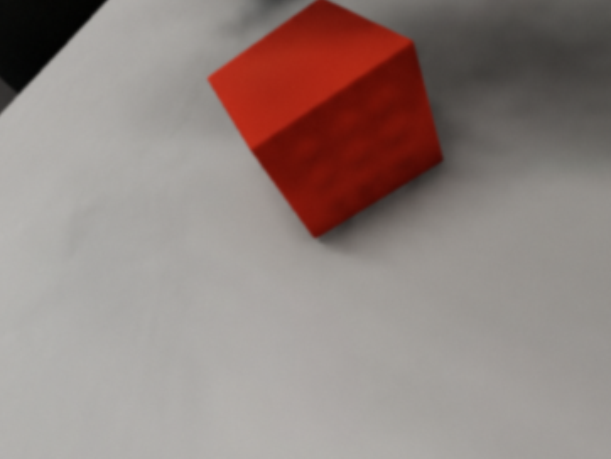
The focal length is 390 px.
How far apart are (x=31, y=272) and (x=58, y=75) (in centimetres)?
32.0

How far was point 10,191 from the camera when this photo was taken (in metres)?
0.27

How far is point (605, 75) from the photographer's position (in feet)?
0.49

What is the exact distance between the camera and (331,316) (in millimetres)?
138

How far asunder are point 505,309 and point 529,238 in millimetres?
22

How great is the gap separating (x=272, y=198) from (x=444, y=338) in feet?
0.27

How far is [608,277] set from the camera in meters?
0.12

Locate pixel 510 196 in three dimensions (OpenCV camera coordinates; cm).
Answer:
(5.7, -1.4, 13.9)

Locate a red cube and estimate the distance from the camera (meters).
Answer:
[355,110], 0.117 meters

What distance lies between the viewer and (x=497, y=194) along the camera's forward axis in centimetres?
14.1

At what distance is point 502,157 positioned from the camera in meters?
0.15

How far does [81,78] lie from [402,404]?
0.41m

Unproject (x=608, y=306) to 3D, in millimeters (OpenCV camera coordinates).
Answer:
(66, 14, 119)

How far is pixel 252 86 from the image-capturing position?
4.89 inches

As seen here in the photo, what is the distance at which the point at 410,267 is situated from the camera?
13.8cm
